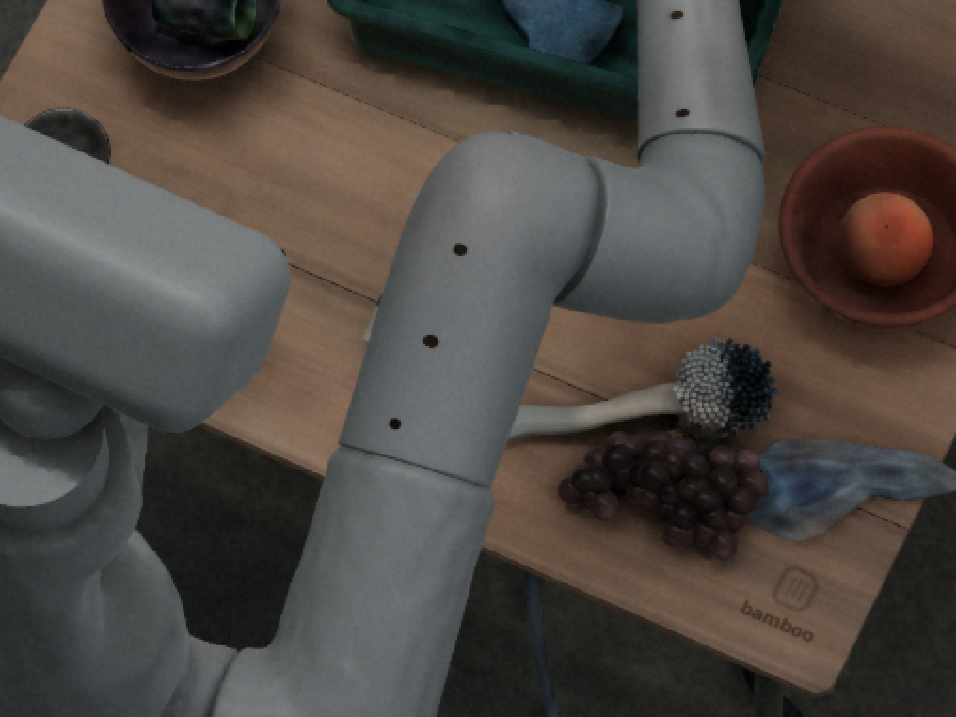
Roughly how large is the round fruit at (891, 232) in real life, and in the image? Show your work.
Physical size ≈ 7.1 cm
Endpoints: (852, 271), (918, 206)
Apparent size = √((918 − 852)² + (271 − 206)²) = 93 px
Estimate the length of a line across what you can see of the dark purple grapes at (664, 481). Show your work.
Physical size ≈ 13.4 cm
Endpoints: (585, 452), (750, 512)
Apparent size = √((750 − 585)² + (512 − 452)²) = 176 px
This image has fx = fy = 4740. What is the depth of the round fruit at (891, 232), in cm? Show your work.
Depth = focal length × physical size ÷ apparent size = 4740 × 7.1 ÷ 93 = 361.9 cm
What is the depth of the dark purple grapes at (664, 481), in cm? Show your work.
Depth = focal length × physical size ÷ apparent size = 4740 × 13.4 ÷ 176 = 360.9 cm
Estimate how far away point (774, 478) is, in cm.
359.0
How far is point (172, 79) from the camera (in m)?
3.756
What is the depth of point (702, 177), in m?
3.269
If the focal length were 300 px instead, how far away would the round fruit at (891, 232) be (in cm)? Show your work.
Depth = focal length × physical size ÷ apparent size = 300 × 7.1 ÷ 93 = 22.9 cm
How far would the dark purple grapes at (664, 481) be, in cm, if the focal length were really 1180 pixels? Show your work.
Depth = focal length × physical size ÷ apparent size = 1180 × 13.4 ÷ 176 = 89.8 cm
